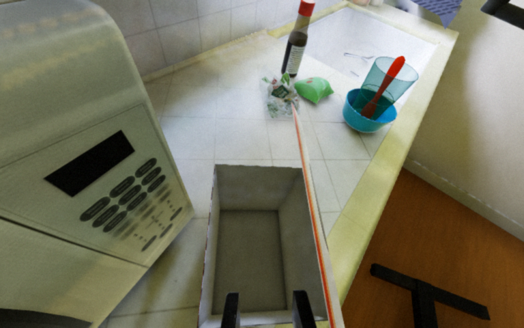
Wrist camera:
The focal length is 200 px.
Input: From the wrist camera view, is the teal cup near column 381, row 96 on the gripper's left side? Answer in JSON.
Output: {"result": false}
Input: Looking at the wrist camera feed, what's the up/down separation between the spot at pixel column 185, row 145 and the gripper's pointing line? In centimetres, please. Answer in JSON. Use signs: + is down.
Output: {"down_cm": -4.9}
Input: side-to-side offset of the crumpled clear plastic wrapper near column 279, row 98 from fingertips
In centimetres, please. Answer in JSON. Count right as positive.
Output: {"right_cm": 3.8}
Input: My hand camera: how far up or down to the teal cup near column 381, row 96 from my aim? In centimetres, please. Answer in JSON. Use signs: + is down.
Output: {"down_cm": -14.3}
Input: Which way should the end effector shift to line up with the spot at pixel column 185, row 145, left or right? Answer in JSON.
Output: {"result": "left"}
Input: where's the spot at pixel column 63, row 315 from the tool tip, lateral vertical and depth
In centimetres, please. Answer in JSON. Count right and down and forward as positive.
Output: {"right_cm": -14.4, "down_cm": 3.5, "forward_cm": 2.1}
